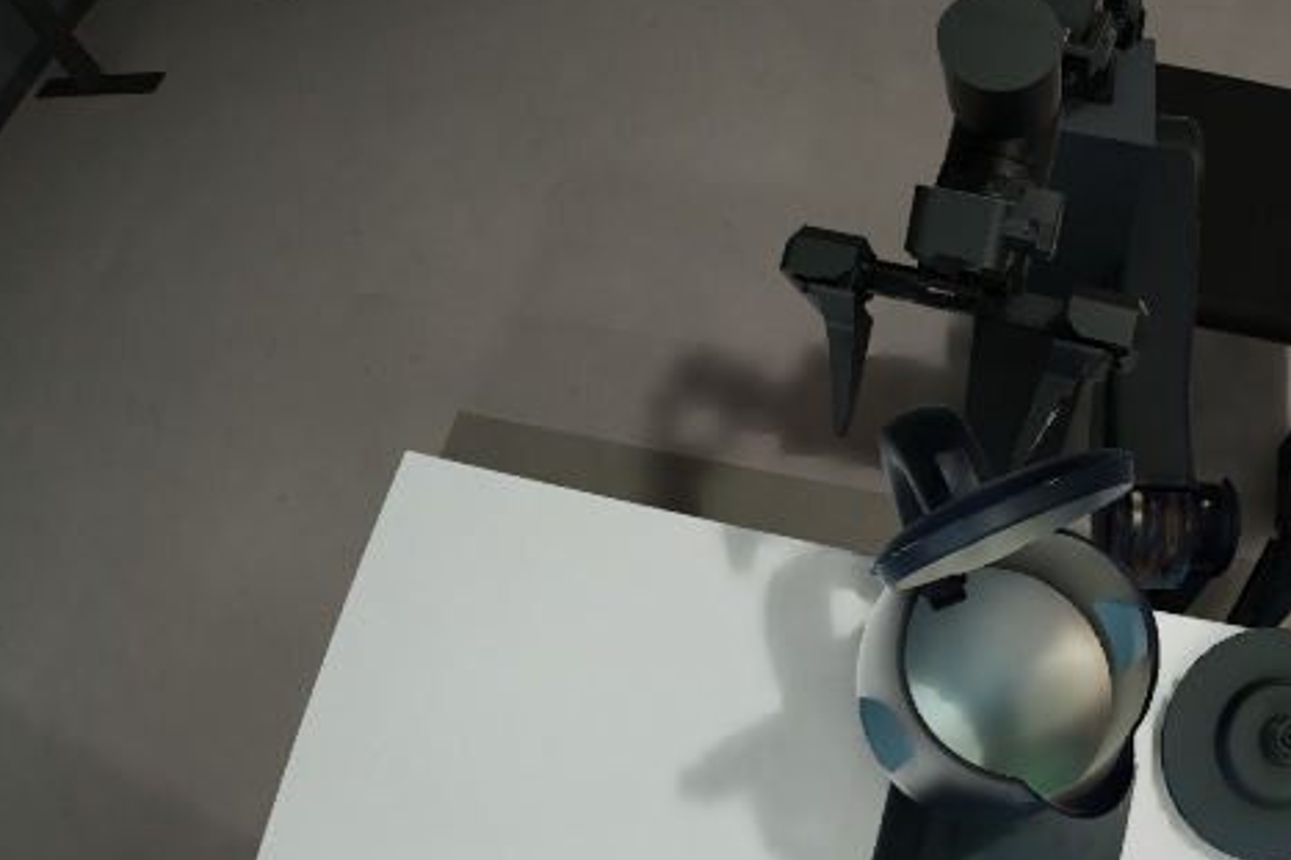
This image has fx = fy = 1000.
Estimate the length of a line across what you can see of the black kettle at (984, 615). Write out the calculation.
True span ~ 13.7 cm
Endpoints: (873, 605), (1158, 633)
Span in the image = sqrt((1158 - 873)**2 + (633 - 605)**2) = 286 px
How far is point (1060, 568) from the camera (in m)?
0.551
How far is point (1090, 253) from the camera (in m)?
0.926
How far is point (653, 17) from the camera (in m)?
2.018
